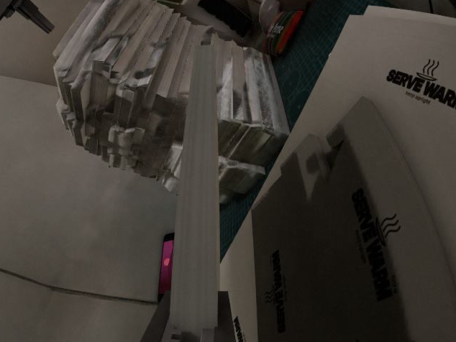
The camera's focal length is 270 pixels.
What's the spacing between the jaw tips and the striped colourful pouch?
=> 0.431 metres
